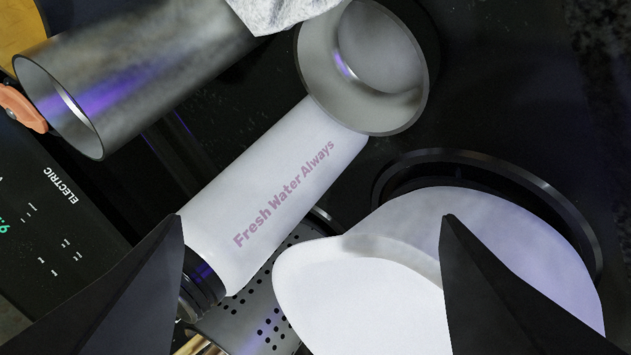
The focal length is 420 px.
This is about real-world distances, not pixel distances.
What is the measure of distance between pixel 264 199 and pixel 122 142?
101 millimetres

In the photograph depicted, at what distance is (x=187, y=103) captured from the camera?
55.6cm

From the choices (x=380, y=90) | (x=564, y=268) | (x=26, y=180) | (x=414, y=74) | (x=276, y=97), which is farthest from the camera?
(x=26, y=180)

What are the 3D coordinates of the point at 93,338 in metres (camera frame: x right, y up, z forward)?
(-0.039, -0.028, 0.074)

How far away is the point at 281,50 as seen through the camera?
395 millimetres

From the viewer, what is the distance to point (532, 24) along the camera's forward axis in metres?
0.258

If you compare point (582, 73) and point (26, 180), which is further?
point (26, 180)

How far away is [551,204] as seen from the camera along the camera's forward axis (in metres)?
0.328

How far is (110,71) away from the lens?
250 mm

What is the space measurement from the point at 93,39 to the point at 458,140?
0.885ft

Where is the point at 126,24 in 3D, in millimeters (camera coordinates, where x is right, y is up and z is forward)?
(-119, 96, 266)

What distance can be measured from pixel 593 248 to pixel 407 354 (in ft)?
0.687

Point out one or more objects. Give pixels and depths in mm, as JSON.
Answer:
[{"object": "dark grey tumbler", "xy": [132, 42], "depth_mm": 262}]

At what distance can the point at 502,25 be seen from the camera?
0.269 meters

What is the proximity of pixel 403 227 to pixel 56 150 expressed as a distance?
0.452m

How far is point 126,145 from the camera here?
0.601m

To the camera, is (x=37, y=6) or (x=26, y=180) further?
(x=26, y=180)

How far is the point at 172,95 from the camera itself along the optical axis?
11.36 inches
